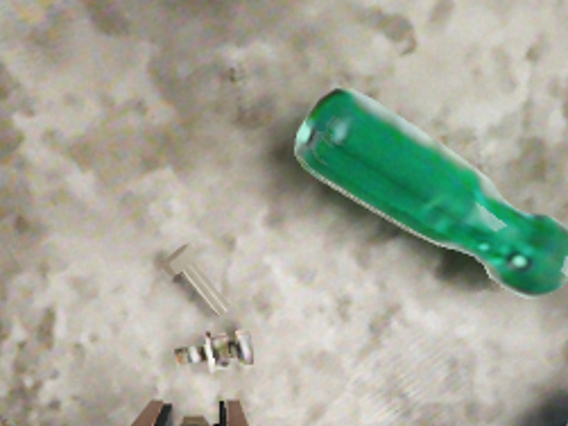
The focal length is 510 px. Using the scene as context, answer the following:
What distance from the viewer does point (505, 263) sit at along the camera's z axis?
16.9 cm

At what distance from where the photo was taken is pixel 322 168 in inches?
6.19

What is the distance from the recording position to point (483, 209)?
0.160 metres

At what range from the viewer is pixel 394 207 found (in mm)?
160

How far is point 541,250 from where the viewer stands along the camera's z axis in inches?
6.49

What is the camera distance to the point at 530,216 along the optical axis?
17.1 cm

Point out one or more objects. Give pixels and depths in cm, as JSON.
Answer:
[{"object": "beige-grey bolt", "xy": [186, 259], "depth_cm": 16.2}, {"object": "green handled screwdriver", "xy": [444, 184], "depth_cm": 15.7}]

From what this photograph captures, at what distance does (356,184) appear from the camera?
0.516 feet

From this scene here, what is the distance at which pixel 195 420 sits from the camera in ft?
0.510
